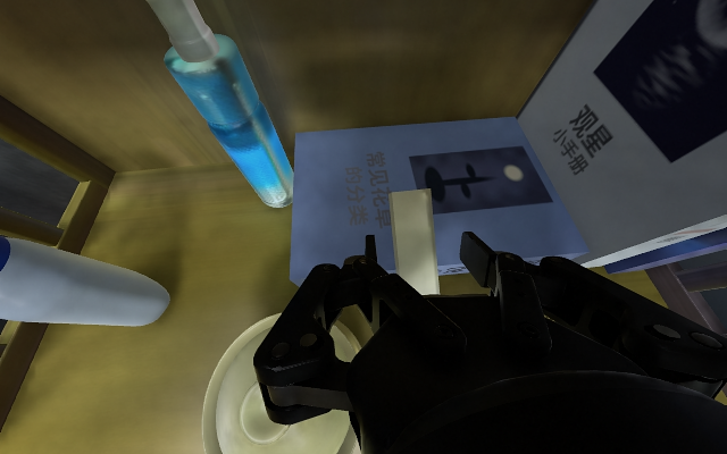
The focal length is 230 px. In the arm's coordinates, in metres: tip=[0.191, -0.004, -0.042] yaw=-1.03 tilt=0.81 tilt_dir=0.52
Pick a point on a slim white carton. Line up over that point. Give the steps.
Slim white carton: at (417, 216)
Spot straight below the gripper: (414, 245)
Gap right in the picture ≈ 0.002 m
Gap up in the picture ≈ 0.020 m
Picture right, in the arm's axes = (cos(yaw), sin(yaw)) = (cos(-1.03), sin(-1.03)) = (0.515, -0.857)
Picture up, in the arm's axes = (-sin(yaw), cos(yaw)) = (0.857, 0.515)
Move = gap right * picture right + gap up * picture up = 0.002 * (0.515, -0.857) + 0.020 * (0.857, 0.515) = (0.018, 0.009) m
Target = tip + move = (0.191, -0.004) + (0.018, 0.009) = (0.209, 0.005) m
Distance to move = sqrt(0.018^2 + 0.009^2) = 0.02012 m
Lined up already (within 0.02 m)? 0.02012 >= 0.02, so no
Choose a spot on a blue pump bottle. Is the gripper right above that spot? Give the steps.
Blue pump bottle: at (256, 150)
Spot straight below the gripper: (414, 245)
Gap right in the picture ≈ -0.124 m
Gap up in the picture ≈ 0.075 m
Picture right, in the arm's axes = (cos(yaw), sin(yaw)) = (cos(-1.03), sin(-1.03)) = (0.515, -0.857)
Picture up, in the arm's axes = (-sin(yaw), cos(yaw)) = (0.857, 0.515)
Move = gap right * picture right + gap up * picture up = -0.124 * (0.515, -0.857) + 0.075 * (0.857, 0.515) = (0.000, 0.145) m
Target = tip + move = (0.191, -0.004) + (0.000, 0.145) = (0.191, 0.141) m
Distance to move = sqrt(0.000^2 + 0.145^2) = 0.145 m
Lined up (within 0.02 m)? 0.145 >= 0.02, so no
